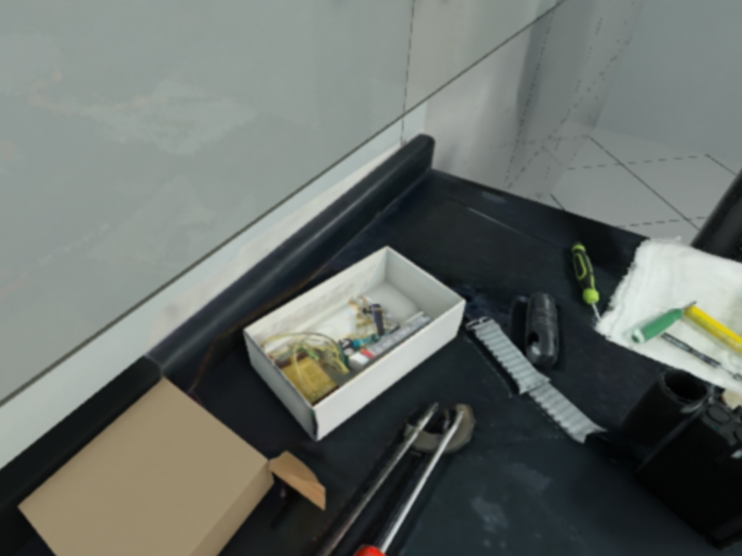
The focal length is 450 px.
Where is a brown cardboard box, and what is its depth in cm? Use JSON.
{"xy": [126, 497], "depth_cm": 28.5}
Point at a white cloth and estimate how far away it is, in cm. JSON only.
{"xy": [666, 288], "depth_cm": 45.6}
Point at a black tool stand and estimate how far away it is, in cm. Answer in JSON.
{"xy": [686, 478], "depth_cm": 28.9}
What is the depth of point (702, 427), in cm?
26.6
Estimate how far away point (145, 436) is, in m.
0.314
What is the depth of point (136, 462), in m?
0.301
